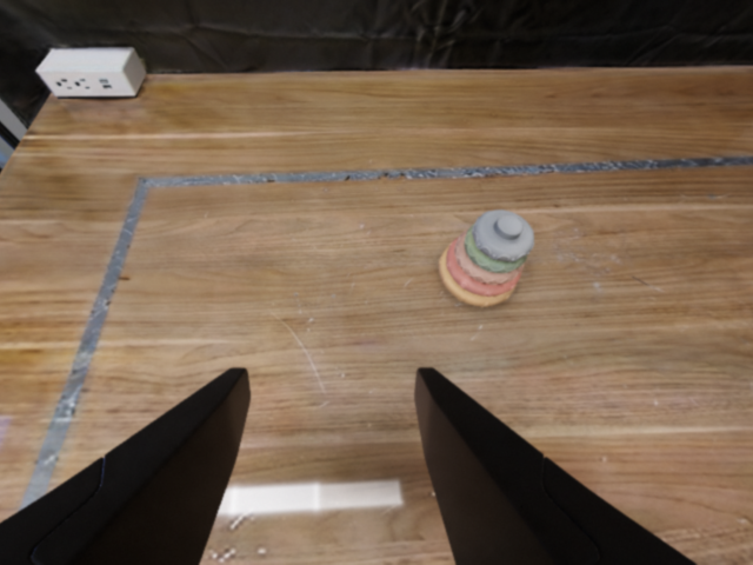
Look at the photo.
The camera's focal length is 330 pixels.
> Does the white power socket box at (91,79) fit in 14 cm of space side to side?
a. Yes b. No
a
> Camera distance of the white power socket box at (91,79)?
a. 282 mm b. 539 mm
b
